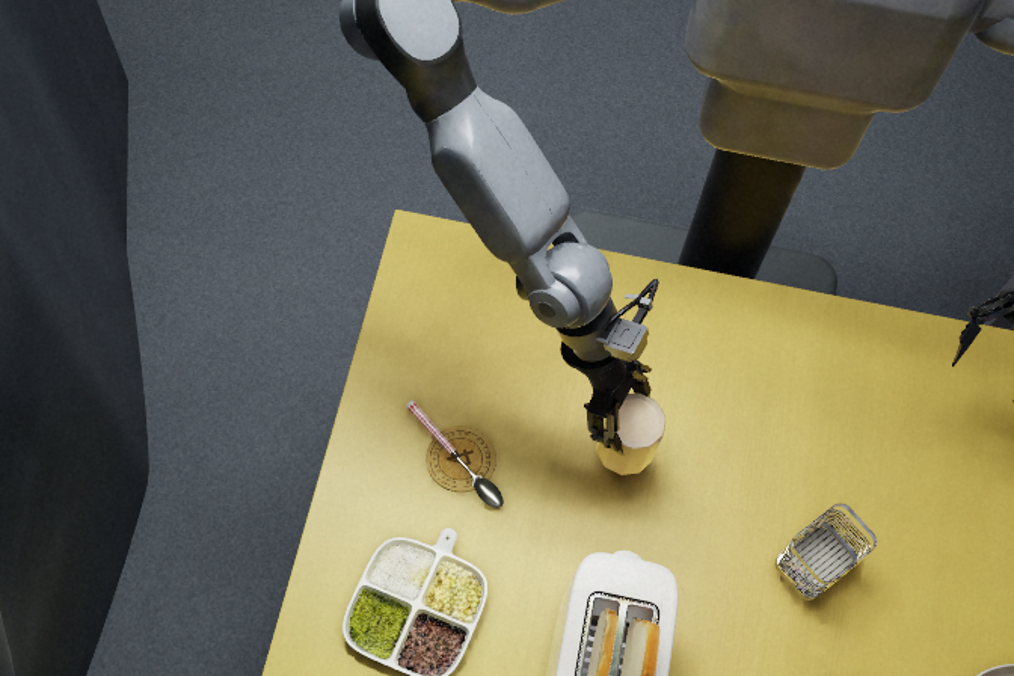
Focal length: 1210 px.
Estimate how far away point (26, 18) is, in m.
2.071
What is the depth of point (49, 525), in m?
1.892
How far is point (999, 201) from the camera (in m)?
2.814
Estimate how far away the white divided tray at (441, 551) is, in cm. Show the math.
Actual size ≈ 20.1 cm
Edges: (390, 666), (449, 528)
Apparent size = √((449 - 390)² + (666 - 528)²) = 150 px
Depth = focal length · actual size / apparent size = 1210 · 20.1 / 150 = 162.1 cm
